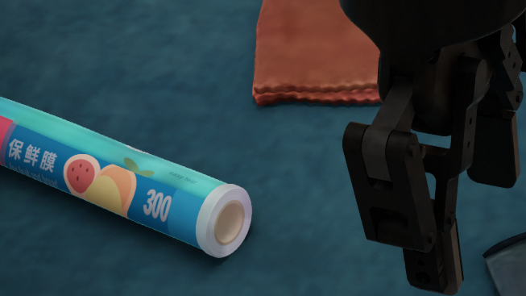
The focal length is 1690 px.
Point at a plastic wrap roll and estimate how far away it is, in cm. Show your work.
Pixel: (89, 161)
Edges: (106, 209), (130, 146)
Span in pixels = √((130 − 106)² + (209 − 146)²) = 67 px
Real span ≈ 4.6 cm
Depth = focal length × real span / span in pixels = 1690 × 4.6 / 67 = 116.0 cm
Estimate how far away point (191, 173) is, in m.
1.146
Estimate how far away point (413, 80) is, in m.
0.603
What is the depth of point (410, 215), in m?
0.612
